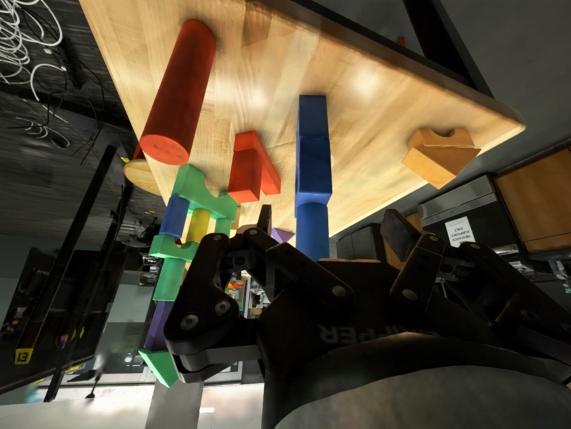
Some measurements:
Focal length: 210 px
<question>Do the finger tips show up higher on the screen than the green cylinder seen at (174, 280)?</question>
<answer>Yes.</answer>
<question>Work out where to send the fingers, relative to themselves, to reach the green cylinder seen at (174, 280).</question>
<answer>235 mm left, 206 mm down and 121 mm forward to get there.</answer>
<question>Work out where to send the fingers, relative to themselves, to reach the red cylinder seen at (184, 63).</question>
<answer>123 mm left, 108 mm up and 73 mm forward to get there.</answer>
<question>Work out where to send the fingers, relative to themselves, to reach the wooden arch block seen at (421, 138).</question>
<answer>176 mm right, 30 mm up and 184 mm forward to get there.</answer>
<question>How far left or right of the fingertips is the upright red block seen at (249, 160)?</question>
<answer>That's 89 mm left.</answer>
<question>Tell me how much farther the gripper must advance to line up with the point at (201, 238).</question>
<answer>201 mm ahead.</answer>
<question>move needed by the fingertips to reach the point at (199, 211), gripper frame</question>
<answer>Move the gripper 220 mm left, 127 mm down and 241 mm forward.</answer>
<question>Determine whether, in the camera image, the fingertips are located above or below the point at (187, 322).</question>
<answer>The fingertips appear above the point at (187, 322) in the camera image.</answer>
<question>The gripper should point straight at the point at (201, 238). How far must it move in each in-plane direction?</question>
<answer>About 209 mm left and 169 mm down.</answer>
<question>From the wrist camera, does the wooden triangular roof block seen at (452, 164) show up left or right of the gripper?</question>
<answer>Right, as far as I can tell.</answer>
